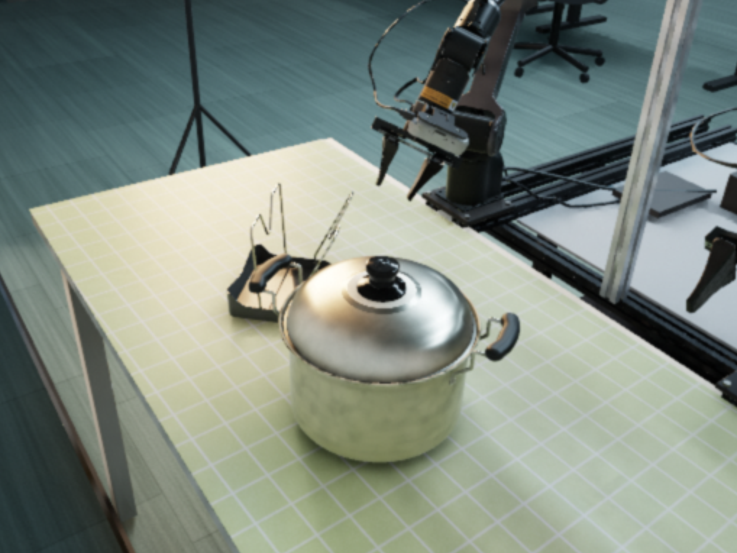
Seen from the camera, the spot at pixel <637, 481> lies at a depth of 32.6 inches.
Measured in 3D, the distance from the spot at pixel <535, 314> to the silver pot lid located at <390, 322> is 14.4 inches.
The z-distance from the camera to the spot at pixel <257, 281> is 33.7 inches.
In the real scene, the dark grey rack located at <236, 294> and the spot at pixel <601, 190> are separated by 30.0 inches, point to point.
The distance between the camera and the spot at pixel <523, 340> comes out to 40.5 inches.
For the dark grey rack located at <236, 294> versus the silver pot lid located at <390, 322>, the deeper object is the dark grey rack.
